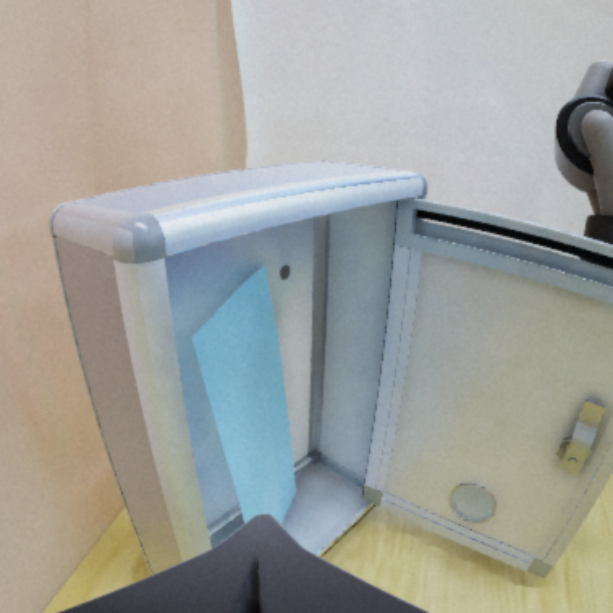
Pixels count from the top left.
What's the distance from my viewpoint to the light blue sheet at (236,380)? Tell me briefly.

Maybe 241mm.

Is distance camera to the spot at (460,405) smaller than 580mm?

yes

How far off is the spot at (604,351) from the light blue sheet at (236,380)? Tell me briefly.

About 207mm apart.

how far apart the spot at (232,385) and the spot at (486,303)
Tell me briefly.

It's about 151mm.

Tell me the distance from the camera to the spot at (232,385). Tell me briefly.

Roughly 235mm from the viewpoint.

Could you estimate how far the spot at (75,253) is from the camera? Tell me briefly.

Close to 160mm.

